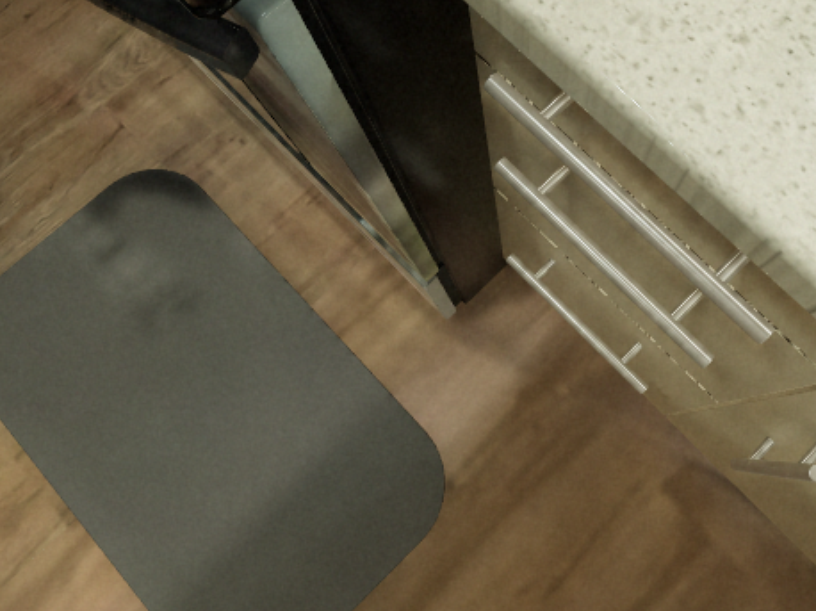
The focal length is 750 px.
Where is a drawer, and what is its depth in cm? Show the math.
Position in the image: (620, 339)
Opposite edges: (499, 224), (691, 409)
Size in the image = √((691 − 499)² + (409 − 224)²) = 267 px
Real size ≈ 30.7 cm
Depth = focal length × real size / size in the image = 750 × 30.7 / 267 = 86.2 cm
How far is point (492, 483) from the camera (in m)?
1.105
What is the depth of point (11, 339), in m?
1.161
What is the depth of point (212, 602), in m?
1.061
